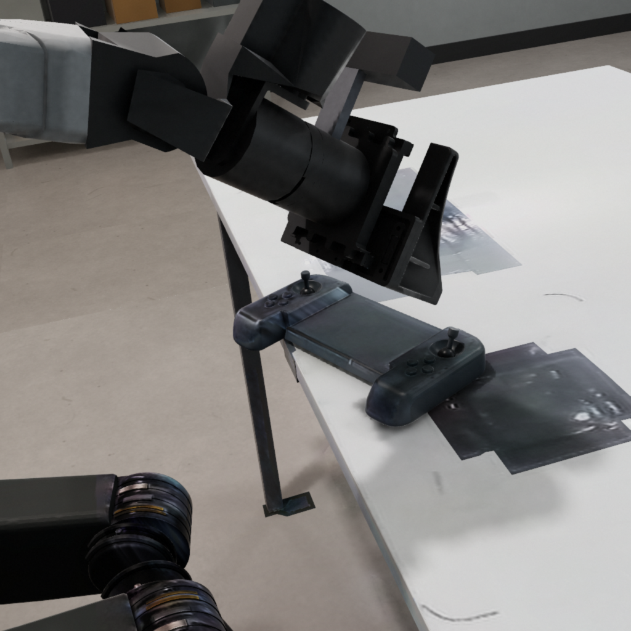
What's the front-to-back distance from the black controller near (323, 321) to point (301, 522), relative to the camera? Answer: Point (301, 522) is farther by 87.1 centimeters.
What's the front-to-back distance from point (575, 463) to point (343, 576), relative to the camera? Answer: Point (343, 576) is farther by 92.3 centimeters.
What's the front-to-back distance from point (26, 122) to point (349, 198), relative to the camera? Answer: Point (349, 198) is farther by 10.9 centimeters.
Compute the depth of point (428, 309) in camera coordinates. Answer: Depth: 81.5 centimeters.
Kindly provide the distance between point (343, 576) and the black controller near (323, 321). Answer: They're about 87.6 centimeters apart.
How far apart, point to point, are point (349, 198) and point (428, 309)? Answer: They're about 28.4 centimeters apart.
